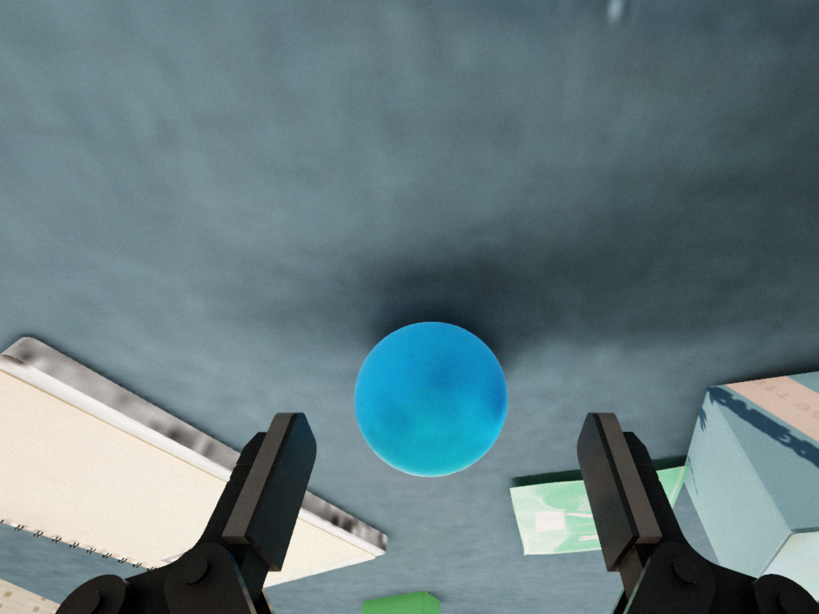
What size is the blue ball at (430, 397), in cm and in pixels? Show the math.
True size: about 4.6 cm
Edges: (430, 322), (430, 476)
Size in pixels = 476 - 322 = 154 px
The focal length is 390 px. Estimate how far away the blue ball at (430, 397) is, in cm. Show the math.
Distance from the camera = focal length * true size / size in pixels = 390 * 4.6 / 154 = 11.6 cm
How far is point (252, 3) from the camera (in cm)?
8.3
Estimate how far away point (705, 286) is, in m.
0.131
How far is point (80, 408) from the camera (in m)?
0.156
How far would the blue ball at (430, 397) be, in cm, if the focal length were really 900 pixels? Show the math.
Distance from the camera = focal length * true size / size in pixels = 900 * 4.6 / 154 = 26.9 cm
